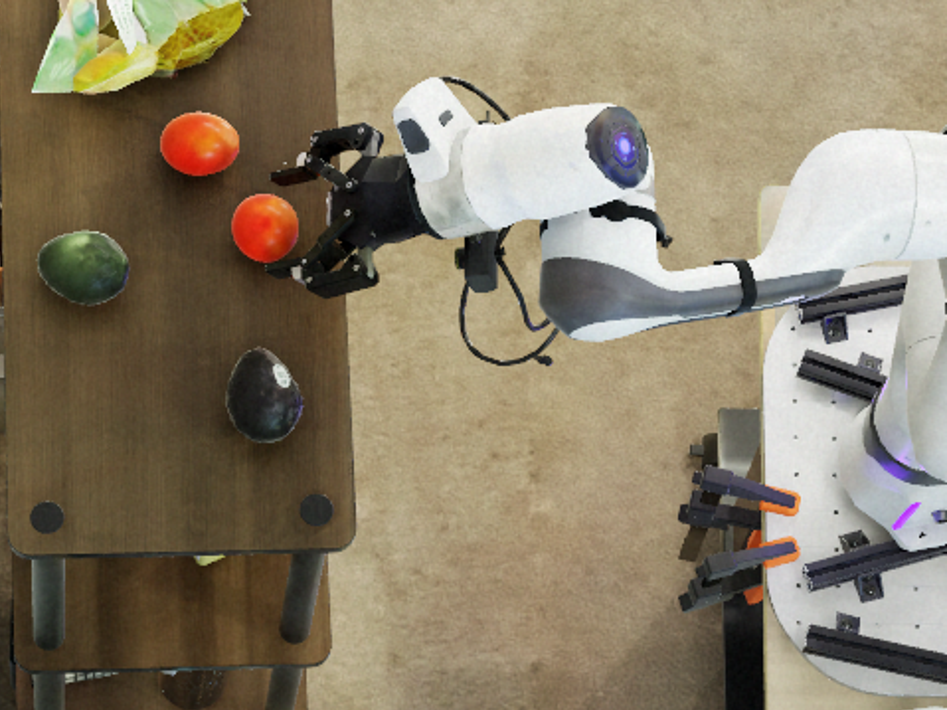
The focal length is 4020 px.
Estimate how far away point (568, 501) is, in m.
4.912
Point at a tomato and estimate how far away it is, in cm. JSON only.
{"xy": [182, 151], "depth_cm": 345.7}
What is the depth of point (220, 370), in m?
3.448
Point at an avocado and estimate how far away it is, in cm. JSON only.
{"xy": [89, 279], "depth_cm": 340.9}
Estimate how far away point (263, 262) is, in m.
3.461
